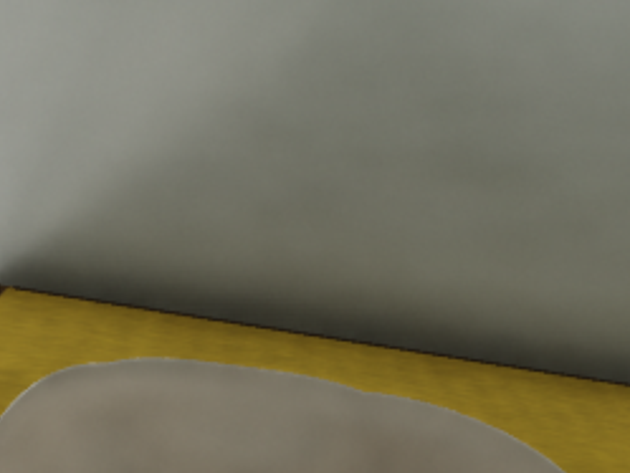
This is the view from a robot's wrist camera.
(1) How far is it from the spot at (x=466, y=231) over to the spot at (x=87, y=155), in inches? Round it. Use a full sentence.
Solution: The estimated distance from the spot at (x=87, y=155) to the spot at (x=466, y=231) is 2 inches.
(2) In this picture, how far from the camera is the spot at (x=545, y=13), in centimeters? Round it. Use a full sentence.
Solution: The spot at (x=545, y=13) sits 19 centimeters from the camera.
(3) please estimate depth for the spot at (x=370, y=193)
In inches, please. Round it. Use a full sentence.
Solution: The spot at (x=370, y=193) lies at roughly 8 inches from the camera.
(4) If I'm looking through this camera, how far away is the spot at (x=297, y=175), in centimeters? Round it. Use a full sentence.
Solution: From the lens, the spot at (x=297, y=175) is about 19 centimeters away.
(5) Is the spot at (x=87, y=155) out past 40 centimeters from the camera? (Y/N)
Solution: N
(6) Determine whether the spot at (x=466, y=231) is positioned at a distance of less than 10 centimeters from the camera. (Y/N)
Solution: N
